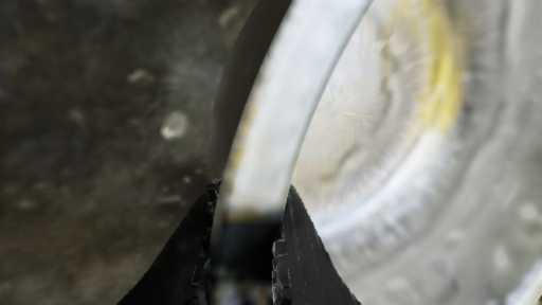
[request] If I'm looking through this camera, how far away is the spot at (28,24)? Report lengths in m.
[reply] Somewhere near 0.135 meters.
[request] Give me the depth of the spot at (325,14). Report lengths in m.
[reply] 0.065 meters, roughly.
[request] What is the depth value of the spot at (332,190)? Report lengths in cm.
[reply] The spot at (332,190) sits about 18.2 centimeters away.
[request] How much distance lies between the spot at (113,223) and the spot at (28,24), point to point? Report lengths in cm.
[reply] Roughly 7.9 centimeters in a straight line.
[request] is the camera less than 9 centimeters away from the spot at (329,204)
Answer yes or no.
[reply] No
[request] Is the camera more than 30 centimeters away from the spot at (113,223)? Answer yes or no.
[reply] No
